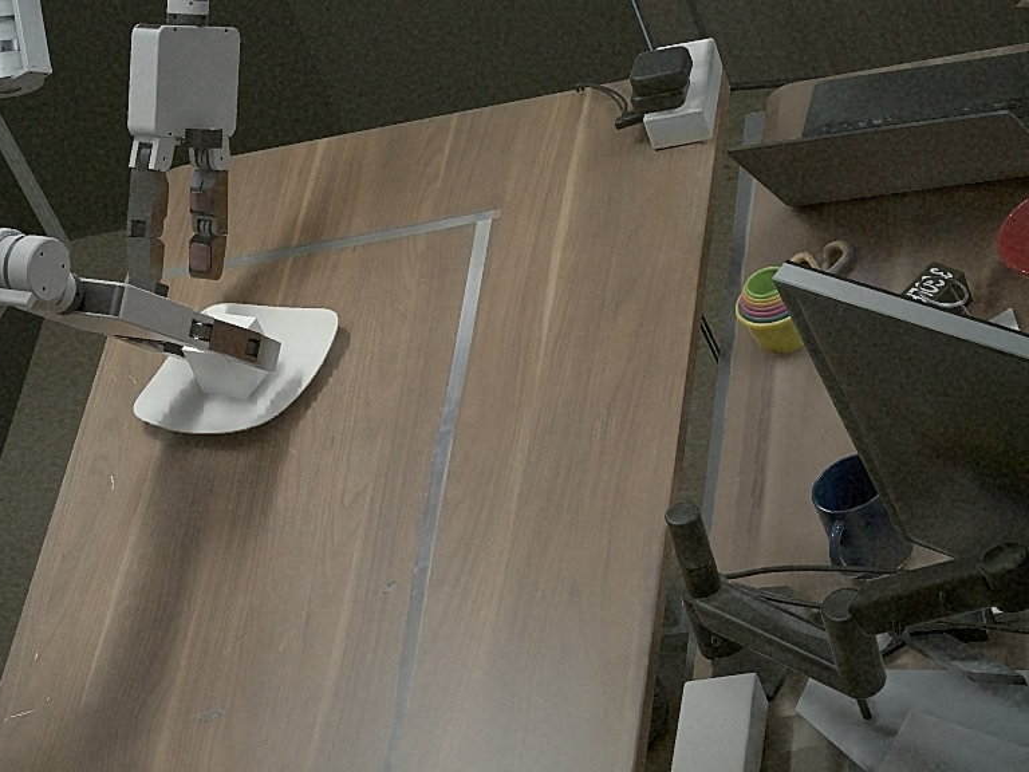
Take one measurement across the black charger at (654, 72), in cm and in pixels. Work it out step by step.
Actual size ≈ 7.3 cm
Endpoints: (629, 77), (692, 66)
Size in pixels = √((692 - 629)² + (77 - 66)²) = 64 px
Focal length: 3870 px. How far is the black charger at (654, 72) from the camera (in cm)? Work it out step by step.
Distance from the camera = focal length · actual size / size in pixels = 3870 · 7.3 / 64 = 441.4 cm
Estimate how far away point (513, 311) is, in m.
4.316
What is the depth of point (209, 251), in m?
4.472
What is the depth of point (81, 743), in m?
4.014
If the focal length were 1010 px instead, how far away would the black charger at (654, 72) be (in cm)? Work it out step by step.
Distance from the camera = focal length · actual size / size in pixels = 1010 · 7.3 / 64 = 115.2 cm
